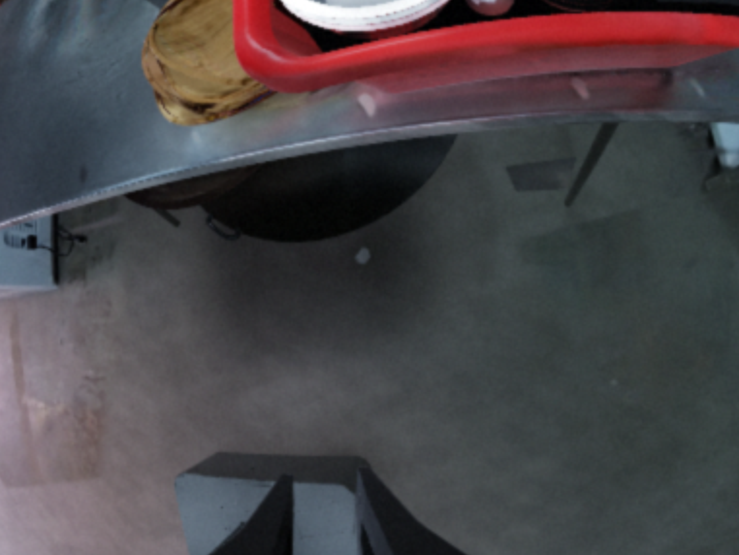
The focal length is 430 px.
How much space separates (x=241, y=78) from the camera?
0.330 metres

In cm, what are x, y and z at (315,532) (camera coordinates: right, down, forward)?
(-11.5, 60.3, 89.1)

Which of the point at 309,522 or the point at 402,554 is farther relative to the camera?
the point at 309,522

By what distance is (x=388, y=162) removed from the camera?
2.887 feet

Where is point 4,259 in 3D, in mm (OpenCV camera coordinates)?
(-1226, -64, 1088)

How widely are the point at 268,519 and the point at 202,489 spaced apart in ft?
3.551

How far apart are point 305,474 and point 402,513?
3.251ft

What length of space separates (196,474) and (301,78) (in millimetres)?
1045

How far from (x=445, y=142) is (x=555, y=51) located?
22.00 inches

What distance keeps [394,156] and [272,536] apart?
2.846 ft

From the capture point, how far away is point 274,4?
226 millimetres

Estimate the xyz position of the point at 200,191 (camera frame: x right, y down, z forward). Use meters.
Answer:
(-0.370, -0.192, 0.888)

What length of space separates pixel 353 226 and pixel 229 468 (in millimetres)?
703

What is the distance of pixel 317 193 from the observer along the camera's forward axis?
2.999 feet

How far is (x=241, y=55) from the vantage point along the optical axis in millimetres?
208

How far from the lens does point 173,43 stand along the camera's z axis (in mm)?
341

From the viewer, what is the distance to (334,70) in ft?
0.652

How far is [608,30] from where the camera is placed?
172 mm

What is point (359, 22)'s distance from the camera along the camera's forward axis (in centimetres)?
19.5
